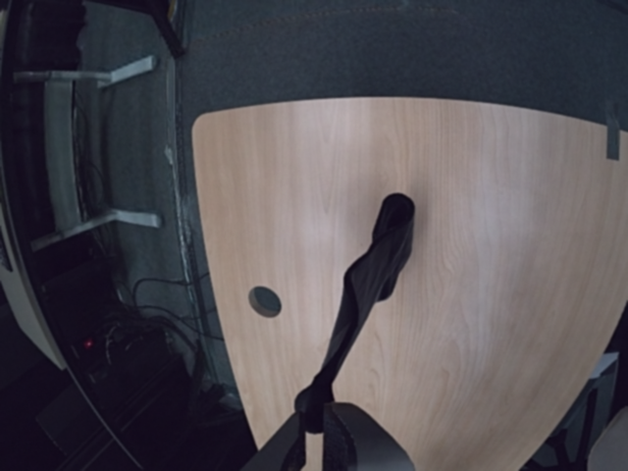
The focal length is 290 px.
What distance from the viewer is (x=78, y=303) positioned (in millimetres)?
1315

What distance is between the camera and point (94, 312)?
1.445m

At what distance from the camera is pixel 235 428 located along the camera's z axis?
57.78 inches

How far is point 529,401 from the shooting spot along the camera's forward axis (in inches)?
12.09

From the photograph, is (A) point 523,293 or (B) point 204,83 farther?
(B) point 204,83

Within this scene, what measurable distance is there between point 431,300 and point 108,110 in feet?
5.462

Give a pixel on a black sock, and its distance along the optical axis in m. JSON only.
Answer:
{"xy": [390, 247], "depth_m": 0.218}

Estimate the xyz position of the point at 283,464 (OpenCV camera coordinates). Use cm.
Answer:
(-1.0, 7.5, 7.4)

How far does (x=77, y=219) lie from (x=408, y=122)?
4.992 feet

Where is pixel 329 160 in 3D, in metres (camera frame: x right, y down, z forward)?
(0.016, -0.077, 0.292)

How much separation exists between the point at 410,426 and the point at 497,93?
909 mm

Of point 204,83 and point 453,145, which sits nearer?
point 453,145

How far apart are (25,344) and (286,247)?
1.732 m

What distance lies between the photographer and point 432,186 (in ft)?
0.883

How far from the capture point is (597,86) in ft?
1.793

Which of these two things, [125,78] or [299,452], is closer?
[299,452]

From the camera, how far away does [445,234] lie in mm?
279

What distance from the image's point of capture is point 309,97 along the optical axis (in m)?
0.883
